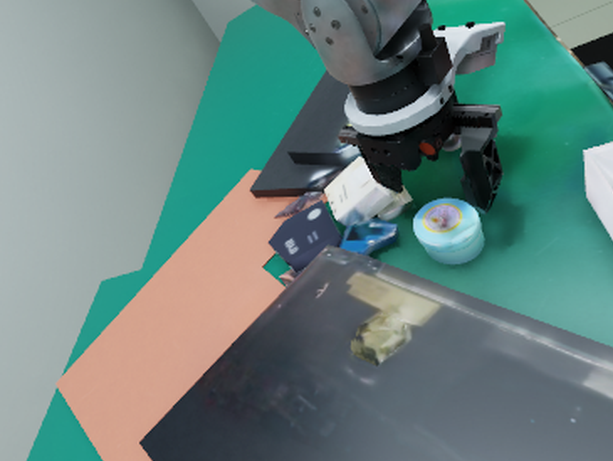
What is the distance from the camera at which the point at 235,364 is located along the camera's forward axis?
0.36 m

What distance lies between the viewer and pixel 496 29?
0.904ft

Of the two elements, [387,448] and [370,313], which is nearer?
[387,448]

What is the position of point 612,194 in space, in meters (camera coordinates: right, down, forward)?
(0.197, -0.024, 0.297)

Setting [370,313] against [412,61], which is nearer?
[412,61]

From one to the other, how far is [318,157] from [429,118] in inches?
9.89

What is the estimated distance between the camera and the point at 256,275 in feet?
1.55

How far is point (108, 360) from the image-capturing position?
0.50m

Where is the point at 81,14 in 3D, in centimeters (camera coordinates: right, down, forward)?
(-105.2, -100.3, 163.7)

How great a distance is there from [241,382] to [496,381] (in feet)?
0.64

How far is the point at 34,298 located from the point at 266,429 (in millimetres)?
1205

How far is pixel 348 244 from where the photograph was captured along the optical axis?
0.42 meters

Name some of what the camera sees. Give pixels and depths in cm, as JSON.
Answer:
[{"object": "light blue cylinder", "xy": [459, 233], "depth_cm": 34.8}, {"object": "small dark package", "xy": [294, 244], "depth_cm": 44.1}, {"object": "cream box", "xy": [350, 204], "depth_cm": 42.2}]

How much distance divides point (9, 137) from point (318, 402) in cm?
143.9

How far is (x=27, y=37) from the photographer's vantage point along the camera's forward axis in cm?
134.6

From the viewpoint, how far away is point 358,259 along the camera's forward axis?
1.204ft

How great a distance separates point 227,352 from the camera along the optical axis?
1.214 feet

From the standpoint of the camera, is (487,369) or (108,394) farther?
(108,394)
